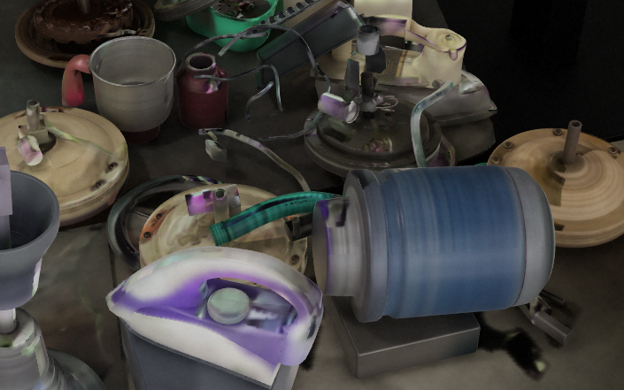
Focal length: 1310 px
> Of the brown fan motor at (x=57, y=23) and the large blue cylinder at (x=408, y=275), which sits deeper in the scene?
A. the brown fan motor B. the large blue cylinder
A.
> Of point (x=280, y=229) and point (x=566, y=69), which sits deeper in the scene?
A. point (x=280, y=229) B. point (x=566, y=69)
B.
> Of the steel mug at (x=130, y=98) and point (x=532, y=242), which sits deeper in the scene?
A. the steel mug at (x=130, y=98) B. point (x=532, y=242)
A.
> Of point (x=408, y=304) and point (x=366, y=140), which sits deeper in the scene?
A. point (x=408, y=304) B. point (x=366, y=140)
B.
> Of point (x=71, y=242) and point (x=365, y=248), which sits deeper in the scene?
A. point (x=71, y=242) B. point (x=365, y=248)
A.
> Distance from point (x=566, y=69) to the brown fan motor at (x=57, y=23)?
A. 0.3 m B. 0.5 m C. 1.3 m D. 0.8 m
C.
> How far is point (x=71, y=242) away from the steel mug at (x=130, y=98)?
A. 0.4 m B. 0.2 m C. 1.0 m D. 2.1 m
B.
